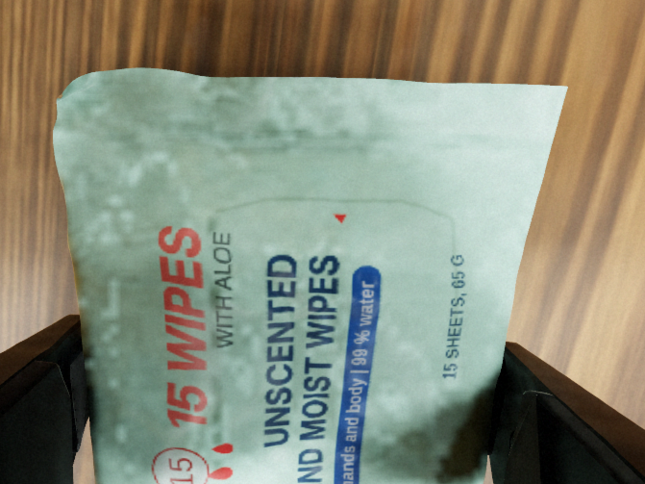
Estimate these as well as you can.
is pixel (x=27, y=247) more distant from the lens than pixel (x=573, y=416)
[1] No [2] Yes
2
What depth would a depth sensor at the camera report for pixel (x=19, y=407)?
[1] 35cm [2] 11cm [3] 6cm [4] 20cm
3
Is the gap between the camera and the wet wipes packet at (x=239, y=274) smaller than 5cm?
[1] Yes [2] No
2
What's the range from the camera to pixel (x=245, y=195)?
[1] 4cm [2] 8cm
2
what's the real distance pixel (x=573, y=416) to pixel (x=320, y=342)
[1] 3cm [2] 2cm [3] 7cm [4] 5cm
1
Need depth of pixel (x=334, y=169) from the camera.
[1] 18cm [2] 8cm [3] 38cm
2
